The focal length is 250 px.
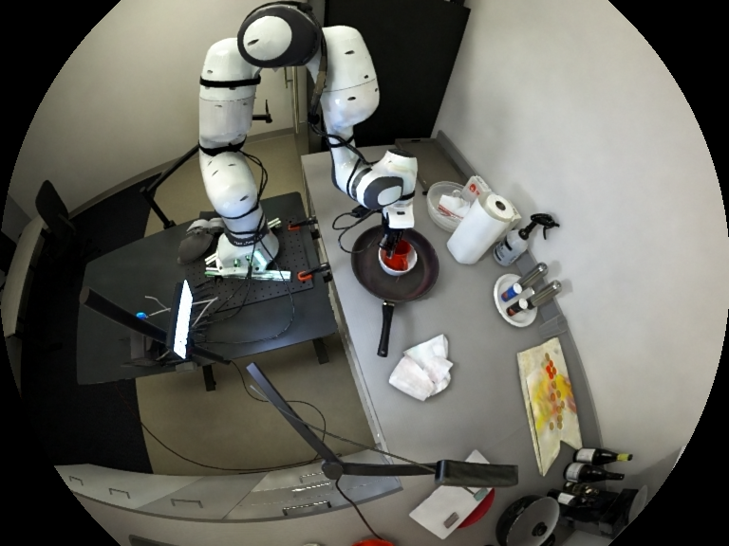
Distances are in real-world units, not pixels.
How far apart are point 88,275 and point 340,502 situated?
1465 millimetres

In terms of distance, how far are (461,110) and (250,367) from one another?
1.376 m

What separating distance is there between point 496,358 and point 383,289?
48.5cm

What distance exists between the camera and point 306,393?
1.478m

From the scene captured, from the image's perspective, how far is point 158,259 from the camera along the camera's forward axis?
2.550 feet

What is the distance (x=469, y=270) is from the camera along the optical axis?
0.938 meters

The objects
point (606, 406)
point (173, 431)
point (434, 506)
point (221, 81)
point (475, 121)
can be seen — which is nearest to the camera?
point (221, 81)

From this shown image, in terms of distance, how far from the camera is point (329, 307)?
0.777 metres

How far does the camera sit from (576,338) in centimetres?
71.7

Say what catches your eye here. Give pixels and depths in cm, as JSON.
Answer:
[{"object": "spray bottle", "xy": [504, 251], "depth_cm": 91.2}, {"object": "yellow patterned cloth", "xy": [558, 415], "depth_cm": 66.3}, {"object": "white folded towel", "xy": [416, 379], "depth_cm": 70.4}, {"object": "drawer", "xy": [285, 480], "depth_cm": 92.4}]

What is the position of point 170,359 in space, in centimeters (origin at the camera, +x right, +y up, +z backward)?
(-60.8, -27.2, -59.3)

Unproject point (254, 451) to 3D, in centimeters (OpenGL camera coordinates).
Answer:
(-71.4, -116.5, -124.5)

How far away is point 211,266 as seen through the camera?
2.549 feet

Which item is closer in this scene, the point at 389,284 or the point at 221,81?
the point at 221,81

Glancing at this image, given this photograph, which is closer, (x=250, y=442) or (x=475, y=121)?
(x=475, y=121)

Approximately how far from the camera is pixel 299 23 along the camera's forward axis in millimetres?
207

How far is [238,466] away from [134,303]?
4.147 feet

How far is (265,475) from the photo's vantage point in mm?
1033
